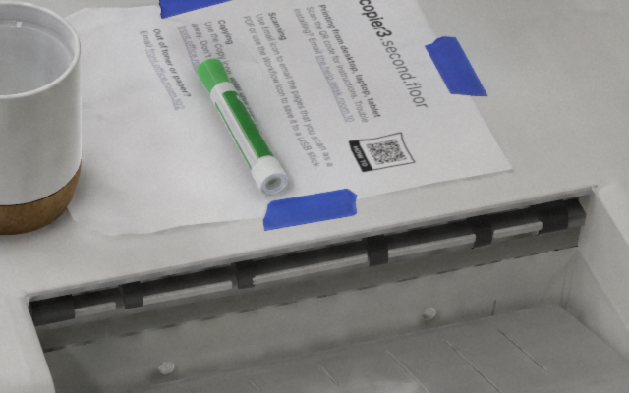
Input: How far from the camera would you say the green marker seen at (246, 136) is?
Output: 1.44 m.
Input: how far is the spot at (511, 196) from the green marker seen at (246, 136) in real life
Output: 0.17 m.
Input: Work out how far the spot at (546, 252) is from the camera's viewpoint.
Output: 1.50 m.
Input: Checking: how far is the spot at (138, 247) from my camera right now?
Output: 1.39 m.
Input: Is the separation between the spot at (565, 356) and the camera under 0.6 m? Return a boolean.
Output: False
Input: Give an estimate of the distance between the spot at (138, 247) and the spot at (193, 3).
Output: 0.24 m.
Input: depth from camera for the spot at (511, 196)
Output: 1.44 m.
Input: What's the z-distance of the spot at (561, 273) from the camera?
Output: 1.51 m.
